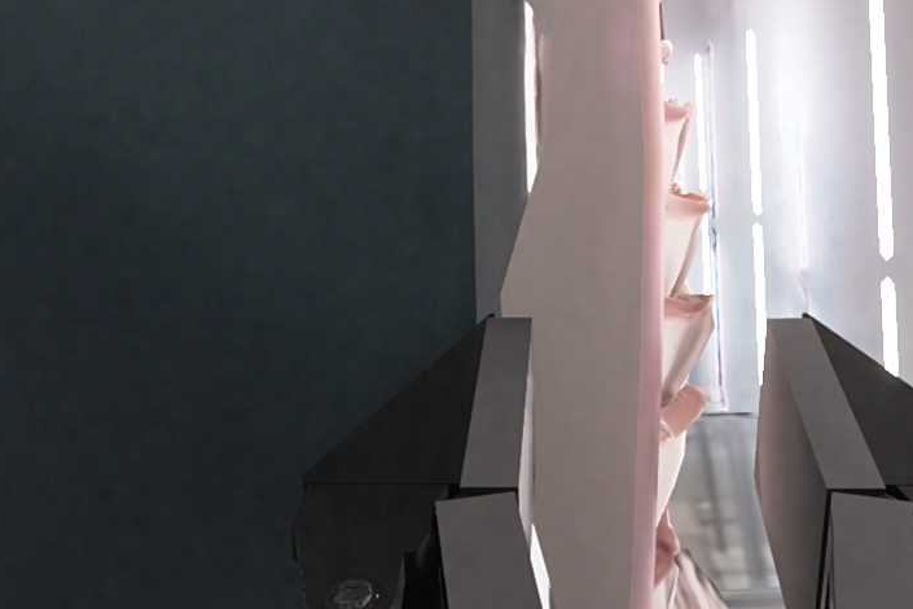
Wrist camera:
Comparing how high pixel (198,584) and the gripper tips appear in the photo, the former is lower.
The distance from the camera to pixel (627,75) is 14.4 cm.
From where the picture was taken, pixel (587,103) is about 15.2 cm away.
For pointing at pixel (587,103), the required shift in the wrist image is up.
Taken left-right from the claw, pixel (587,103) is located 0.8 cm left.
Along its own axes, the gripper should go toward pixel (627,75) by 0.3 cm left and 4.3 cm up.
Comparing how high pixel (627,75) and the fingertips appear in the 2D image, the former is higher.
